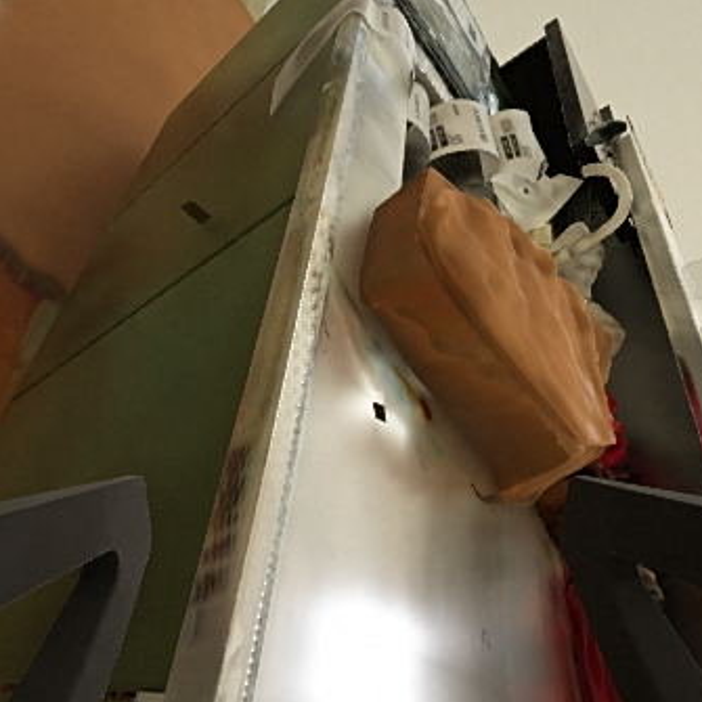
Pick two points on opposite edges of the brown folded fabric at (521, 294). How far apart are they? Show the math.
Real size ≈ 30.1 cm
Edges: (442, 189), (607, 409)
Apparent size = √((607 − 442)² + (409 − 189)²) = 275 px
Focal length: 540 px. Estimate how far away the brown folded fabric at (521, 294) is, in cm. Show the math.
Depth = focal length × real size / apparent size = 540 × 30.1 / 275 = 59.1 cm
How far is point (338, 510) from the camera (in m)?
0.409
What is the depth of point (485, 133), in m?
0.919
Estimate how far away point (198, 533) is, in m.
0.384
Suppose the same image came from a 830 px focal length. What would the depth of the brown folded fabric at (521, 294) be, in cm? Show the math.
Depth = focal length × real size / apparent size = 830 × 30.1 / 275 = 90.8 cm
